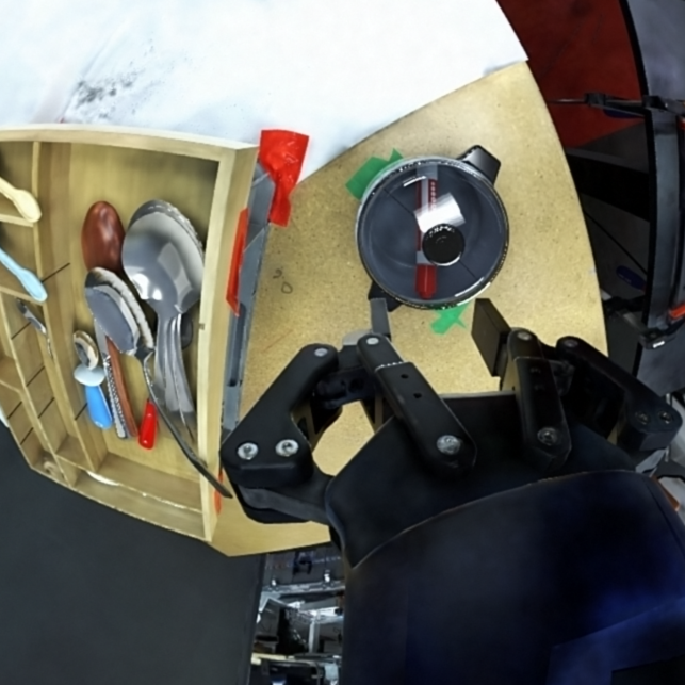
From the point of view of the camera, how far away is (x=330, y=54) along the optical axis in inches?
9.32

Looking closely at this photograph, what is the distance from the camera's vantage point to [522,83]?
0.773 ft

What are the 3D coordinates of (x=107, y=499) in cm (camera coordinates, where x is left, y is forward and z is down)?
(31.9, 37.5, 20.8)

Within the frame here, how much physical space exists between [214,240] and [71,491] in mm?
687

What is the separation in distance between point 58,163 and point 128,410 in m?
0.225

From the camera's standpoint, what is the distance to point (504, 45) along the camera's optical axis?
0.706 feet

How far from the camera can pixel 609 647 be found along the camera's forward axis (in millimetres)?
19

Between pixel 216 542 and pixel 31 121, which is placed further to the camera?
pixel 216 542

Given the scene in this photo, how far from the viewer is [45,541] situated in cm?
42.2

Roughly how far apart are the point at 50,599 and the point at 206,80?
81.2 centimetres

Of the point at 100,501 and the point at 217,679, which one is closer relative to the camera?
the point at 100,501

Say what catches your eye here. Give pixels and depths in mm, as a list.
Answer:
- transparent pot lid (446,231): 232 mm
- silver serving utensil (181,376): 257 mm
- silver spoon (119,308): 235 mm
- blue handled utensil (103,418): 300 mm

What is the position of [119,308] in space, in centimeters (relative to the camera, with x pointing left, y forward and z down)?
(17.1, 23.5, -2.6)

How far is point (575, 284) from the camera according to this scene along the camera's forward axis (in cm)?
34.0

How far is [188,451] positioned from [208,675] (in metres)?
0.745

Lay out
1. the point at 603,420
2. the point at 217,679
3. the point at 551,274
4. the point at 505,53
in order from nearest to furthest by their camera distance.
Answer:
the point at 603,420
the point at 505,53
the point at 551,274
the point at 217,679

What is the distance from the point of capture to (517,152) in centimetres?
27.4

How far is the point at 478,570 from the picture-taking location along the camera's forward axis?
0.036m
